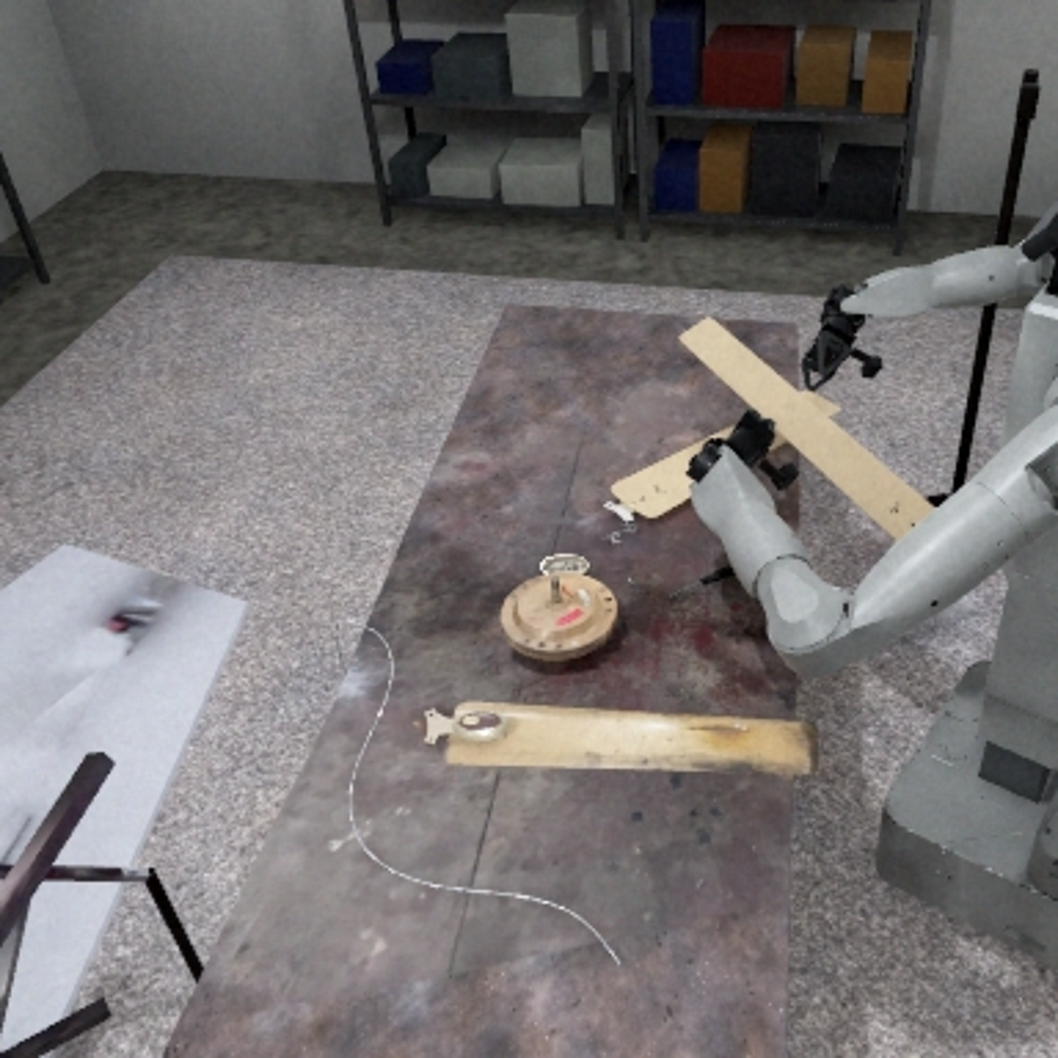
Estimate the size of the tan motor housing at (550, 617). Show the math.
Actual size ≈ 19.3 cm
Edge pixels: (501, 617), (616, 617)
Size in the image = 616 − 501 = 115 px
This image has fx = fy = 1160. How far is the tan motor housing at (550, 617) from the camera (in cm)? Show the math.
Distance from the camera = focal length × actual size / size in the image = 1160 × 19.3 / 115 = 194.7 cm
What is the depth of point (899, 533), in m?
2.046
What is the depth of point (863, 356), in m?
2.222
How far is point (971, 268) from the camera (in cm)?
220.1
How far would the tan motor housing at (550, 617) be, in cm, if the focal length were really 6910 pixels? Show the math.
Distance from the camera = focal length × actual size / size in the image = 6910 × 19.3 / 115 = 1159.7 cm
